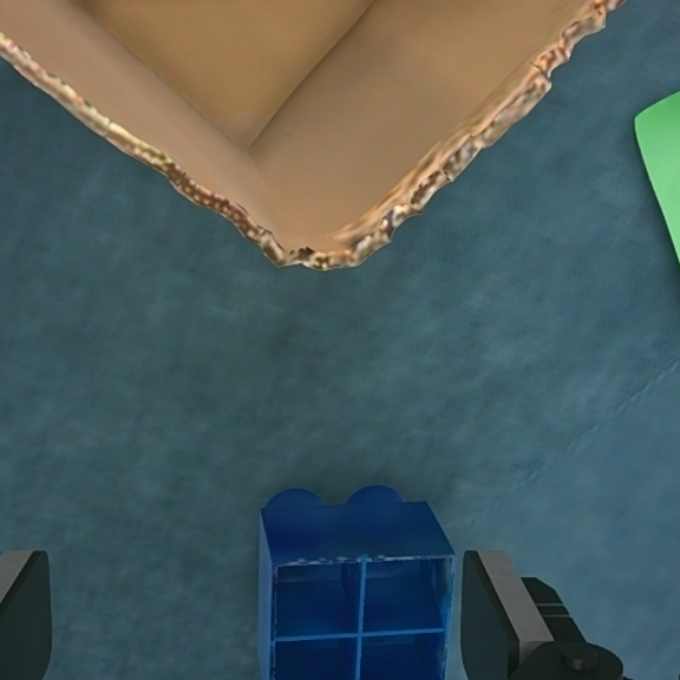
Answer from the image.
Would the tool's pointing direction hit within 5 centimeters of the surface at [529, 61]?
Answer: No
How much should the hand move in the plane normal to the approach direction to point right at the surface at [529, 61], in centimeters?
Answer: It's 5.4 centimeters to the right and 9.7 centimeters up in the gripper's frame.
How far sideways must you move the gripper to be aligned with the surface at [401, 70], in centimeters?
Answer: 3.5 centimeters to the right.
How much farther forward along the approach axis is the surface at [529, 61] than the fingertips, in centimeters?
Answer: 3.8 centimeters.
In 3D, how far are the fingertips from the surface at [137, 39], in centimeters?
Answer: Distance is 20.9 centimeters.
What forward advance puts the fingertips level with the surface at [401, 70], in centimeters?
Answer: Approximately 9.6 centimeters.
